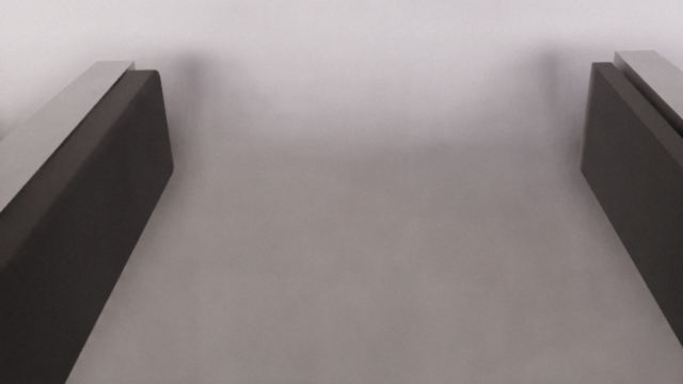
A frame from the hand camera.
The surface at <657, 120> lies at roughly 6.3 centimetres from the camera.
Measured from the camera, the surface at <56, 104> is 6.8 centimetres away.
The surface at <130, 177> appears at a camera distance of 6.9 centimetres.
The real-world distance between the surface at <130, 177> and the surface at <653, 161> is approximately 4.6 centimetres.
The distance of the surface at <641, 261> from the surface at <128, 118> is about 4.8 centimetres.
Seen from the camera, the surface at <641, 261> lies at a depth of 6.3 centimetres.
